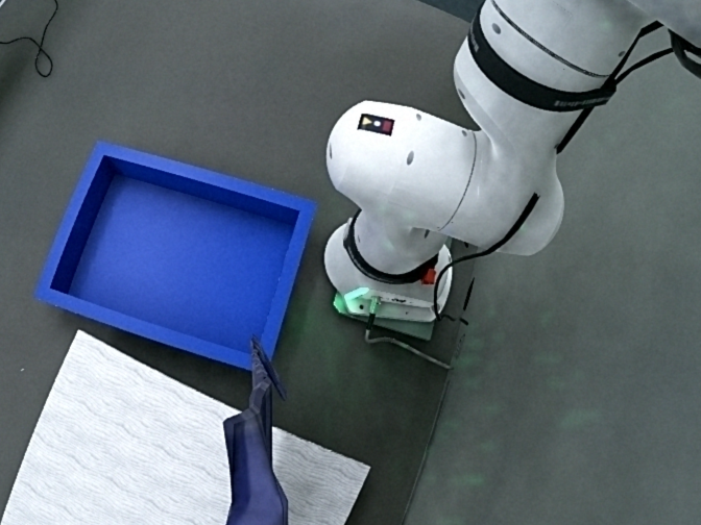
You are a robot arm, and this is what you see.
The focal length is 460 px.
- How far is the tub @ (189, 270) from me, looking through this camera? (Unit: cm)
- roughly 72.0 centimetres
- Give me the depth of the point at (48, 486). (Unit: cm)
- roughly 50.6 centimetres
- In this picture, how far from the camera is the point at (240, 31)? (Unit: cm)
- roughly 86.2 centimetres
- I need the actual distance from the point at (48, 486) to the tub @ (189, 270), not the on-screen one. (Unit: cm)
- roughly 41.2 centimetres
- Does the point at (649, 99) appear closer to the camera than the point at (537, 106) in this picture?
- nope
